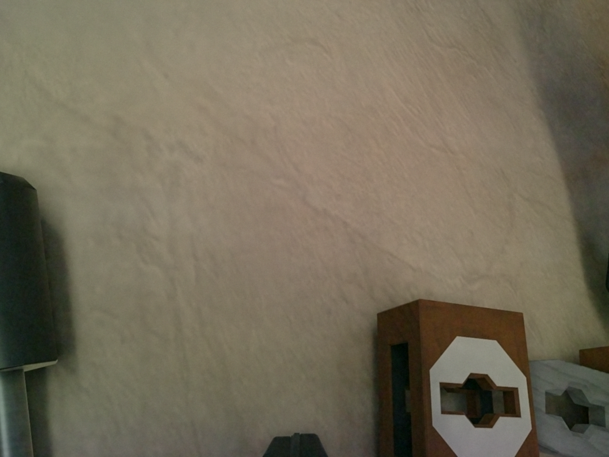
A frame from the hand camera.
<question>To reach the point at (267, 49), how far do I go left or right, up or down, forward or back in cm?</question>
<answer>0.8 centimetres to the left, 6.4 centimetres up, 7.3 centimetres forward.</answer>
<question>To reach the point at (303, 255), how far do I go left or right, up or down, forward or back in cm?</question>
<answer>0.1 centimetres to the right, 2.0 centimetres up, 4.1 centimetres forward.</answer>
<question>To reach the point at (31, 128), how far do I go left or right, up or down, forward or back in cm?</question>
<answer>5.3 centimetres to the left, 5.0 centimetres up, 3.6 centimetres forward.</answer>
